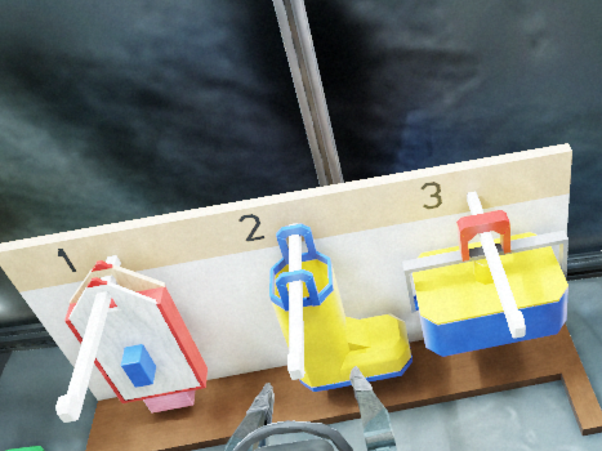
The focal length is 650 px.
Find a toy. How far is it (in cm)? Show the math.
Location: (493, 330)
Edges: (424, 335), (567, 312)
Size in pixels = √((567 - 424)² + (335 - 312)²) = 145 px
Real size ≈ 12.0 cm
Distance = focal length · real size / size in pixels = 650 · 12.0 / 145 = 53.8 cm
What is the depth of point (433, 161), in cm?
62.6
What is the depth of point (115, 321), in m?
0.52
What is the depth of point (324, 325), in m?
0.53
